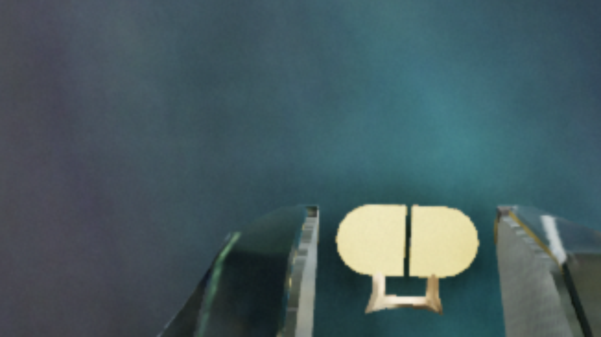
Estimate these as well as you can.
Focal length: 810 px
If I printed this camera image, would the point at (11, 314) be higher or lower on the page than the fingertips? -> lower
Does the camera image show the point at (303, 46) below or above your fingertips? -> above
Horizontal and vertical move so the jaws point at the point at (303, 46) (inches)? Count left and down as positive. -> (0.6, -0.7)
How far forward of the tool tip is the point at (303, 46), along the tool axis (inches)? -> 0.8
